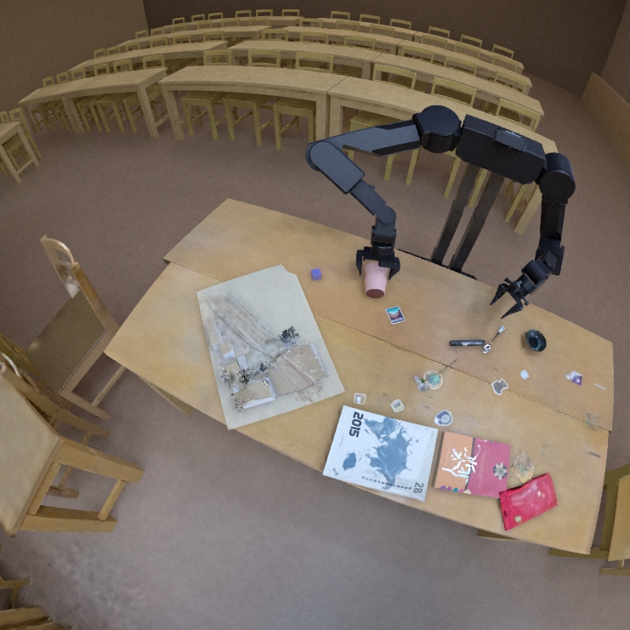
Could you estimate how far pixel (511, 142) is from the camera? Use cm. About 70.3 centimetres.
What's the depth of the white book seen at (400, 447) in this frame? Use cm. 83.9 centimetres.
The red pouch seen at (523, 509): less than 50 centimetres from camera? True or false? False.
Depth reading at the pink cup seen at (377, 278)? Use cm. Roughly 109.0 centimetres from the viewpoint.
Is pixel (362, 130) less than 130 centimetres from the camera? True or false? True.
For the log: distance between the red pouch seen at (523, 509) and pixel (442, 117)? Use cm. About 116.8 centimetres, straight-line.
